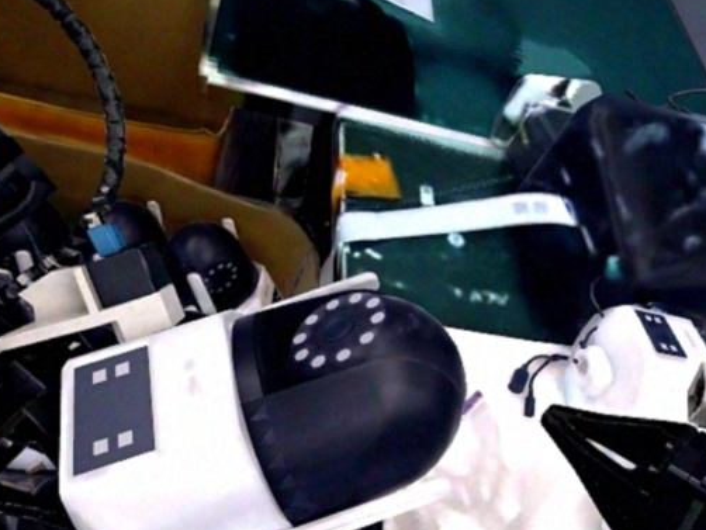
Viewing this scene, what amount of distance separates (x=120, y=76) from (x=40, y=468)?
0.92 m

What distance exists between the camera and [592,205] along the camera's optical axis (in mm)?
693

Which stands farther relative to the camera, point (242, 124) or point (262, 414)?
point (242, 124)

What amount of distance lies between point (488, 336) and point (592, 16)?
2.751 ft

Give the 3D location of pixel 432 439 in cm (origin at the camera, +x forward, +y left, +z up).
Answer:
(31.4, -3.9, -8.6)

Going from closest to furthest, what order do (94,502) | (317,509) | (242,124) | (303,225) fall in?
(94,502) → (317,509) → (303,225) → (242,124)

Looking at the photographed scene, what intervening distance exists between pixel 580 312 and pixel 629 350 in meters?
0.12

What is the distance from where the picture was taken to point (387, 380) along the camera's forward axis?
30.1 cm

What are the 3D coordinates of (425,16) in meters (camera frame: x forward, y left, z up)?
(1.059, -0.119, 0.407)

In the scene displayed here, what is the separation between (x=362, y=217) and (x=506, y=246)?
20.0 centimetres

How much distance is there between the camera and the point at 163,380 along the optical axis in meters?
0.31

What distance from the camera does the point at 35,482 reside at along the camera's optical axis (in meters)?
0.70

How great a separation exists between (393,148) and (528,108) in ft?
0.69

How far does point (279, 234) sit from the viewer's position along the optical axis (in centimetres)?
93.7

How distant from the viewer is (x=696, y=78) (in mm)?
1236

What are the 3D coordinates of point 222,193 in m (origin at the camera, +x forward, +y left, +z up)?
(0.884, 0.175, 0.097)

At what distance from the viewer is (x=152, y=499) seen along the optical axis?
288 millimetres

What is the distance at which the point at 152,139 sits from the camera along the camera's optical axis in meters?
0.91

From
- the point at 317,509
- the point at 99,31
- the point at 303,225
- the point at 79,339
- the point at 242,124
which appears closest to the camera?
the point at 317,509

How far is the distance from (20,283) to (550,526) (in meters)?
0.51

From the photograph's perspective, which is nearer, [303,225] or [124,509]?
[124,509]

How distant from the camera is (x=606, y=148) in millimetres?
695

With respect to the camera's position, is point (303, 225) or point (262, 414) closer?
point (262, 414)
